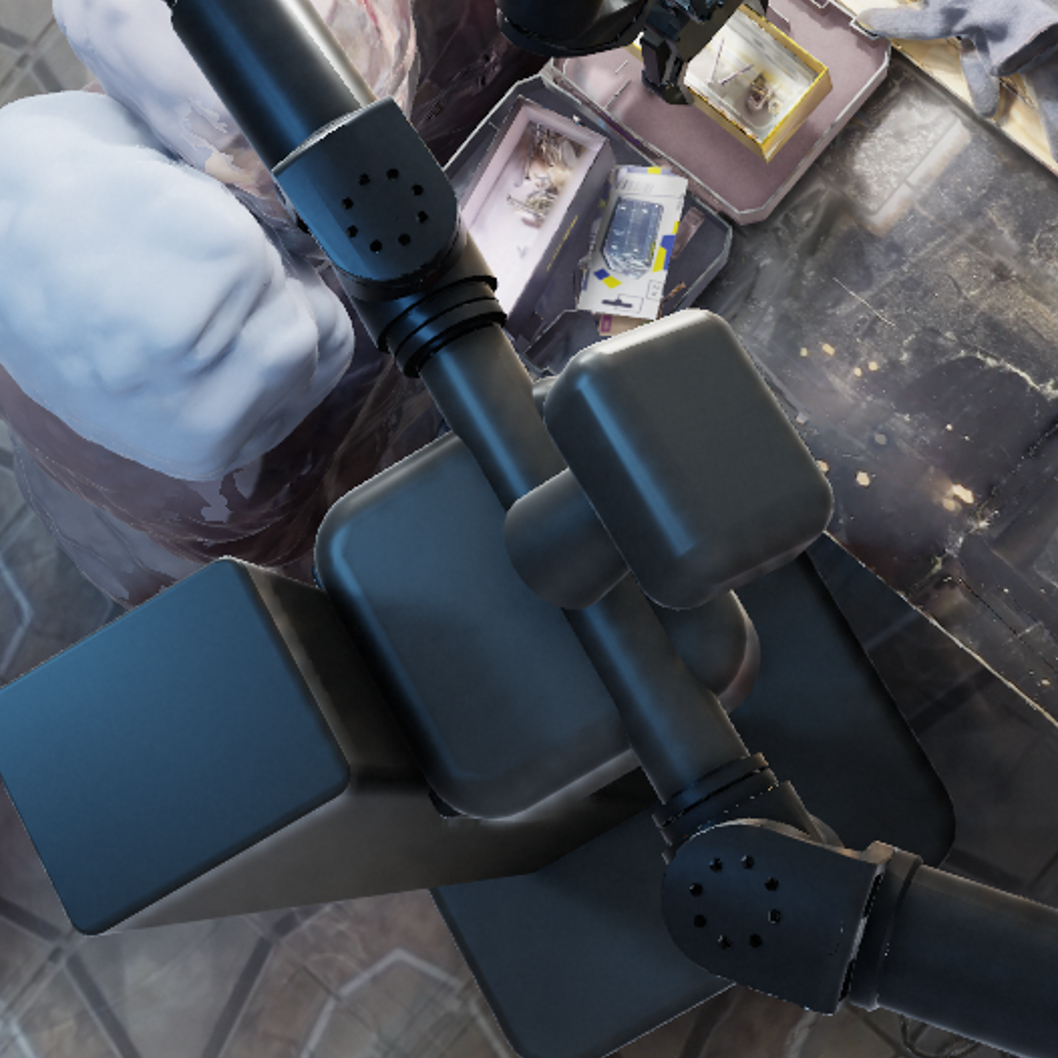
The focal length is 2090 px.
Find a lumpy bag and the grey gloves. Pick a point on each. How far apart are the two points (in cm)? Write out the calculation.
Lumpy bag: at (111, 270), depth ≈ 164.2 cm
Grey gloves: at (1004, 15), depth ≈ 169.0 cm
Offset in the image plane ≈ 74.3 cm
Depth offset = 169.0 - 164.2 = 4.8 cm
Distance = √(offset in the image plane² + depth offset²) = √(74.3² + 4.8²) = 74.5 cm
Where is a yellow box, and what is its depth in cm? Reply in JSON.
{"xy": [775, 145], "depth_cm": 173.0}
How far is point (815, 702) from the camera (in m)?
2.33
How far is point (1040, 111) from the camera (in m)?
1.72
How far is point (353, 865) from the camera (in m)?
1.45
